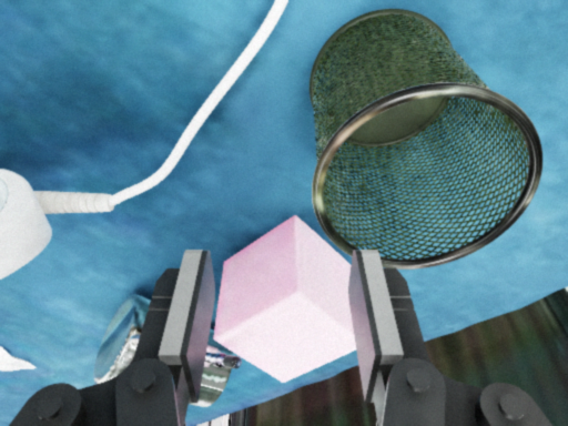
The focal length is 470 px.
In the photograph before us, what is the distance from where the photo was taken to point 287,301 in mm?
270

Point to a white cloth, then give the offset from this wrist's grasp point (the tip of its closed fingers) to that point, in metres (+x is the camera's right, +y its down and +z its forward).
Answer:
(4,362), offset (-0.251, 0.114, 0.281)

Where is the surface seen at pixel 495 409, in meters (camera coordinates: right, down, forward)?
(0.044, 0.041, 0.097)

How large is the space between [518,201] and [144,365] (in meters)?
0.153

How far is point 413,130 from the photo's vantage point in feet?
0.894

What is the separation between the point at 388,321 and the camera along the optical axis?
115mm

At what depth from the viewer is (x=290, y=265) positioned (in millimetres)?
285

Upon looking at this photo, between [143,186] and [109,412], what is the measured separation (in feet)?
0.542

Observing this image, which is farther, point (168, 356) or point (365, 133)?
point (365, 133)

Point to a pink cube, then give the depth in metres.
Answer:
(295,291), 0.266 metres

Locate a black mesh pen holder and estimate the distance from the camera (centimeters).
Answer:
(394,100), 15.5 centimeters

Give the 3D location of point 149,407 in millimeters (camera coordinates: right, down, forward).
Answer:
(-28, 41, 97)

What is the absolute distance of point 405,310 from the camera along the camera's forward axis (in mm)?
123

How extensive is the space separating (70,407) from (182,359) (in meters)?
0.025

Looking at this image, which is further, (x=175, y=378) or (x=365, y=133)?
(x=365, y=133)

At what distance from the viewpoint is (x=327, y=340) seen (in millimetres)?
294

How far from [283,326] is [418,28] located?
0.594ft

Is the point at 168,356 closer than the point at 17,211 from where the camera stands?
Yes

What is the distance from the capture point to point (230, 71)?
22.3 centimetres

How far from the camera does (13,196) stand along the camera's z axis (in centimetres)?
23.5
